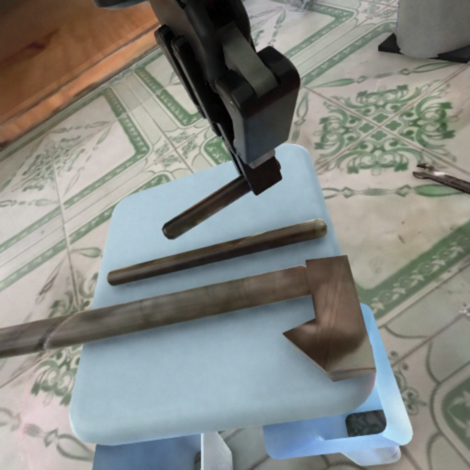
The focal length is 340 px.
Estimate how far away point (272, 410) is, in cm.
20.6
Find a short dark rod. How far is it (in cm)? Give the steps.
Pixel: (198, 214)
Edges: (201, 200), (211, 216)
Size in the image = √((211 - 201)² + (216 - 200)²) = 19 px
Physical size ≈ 1.2 cm
Depth = focal length × physical size / size in the image = 340 × 1.2 / 19 = 21.5 cm
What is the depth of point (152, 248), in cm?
31.9
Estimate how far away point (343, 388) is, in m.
0.196
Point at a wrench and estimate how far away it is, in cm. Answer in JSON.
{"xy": [443, 178], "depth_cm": 45.1}
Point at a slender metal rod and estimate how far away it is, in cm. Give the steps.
Pixel: (199, 258)
Edges: (107, 281), (327, 226)
Size in the image = √((327 - 107)² + (281 - 226)²) = 227 px
Physical size ≈ 19.2 cm
Depth = focal length × physical size / size in the image = 340 × 19.2 / 227 = 28.8 cm
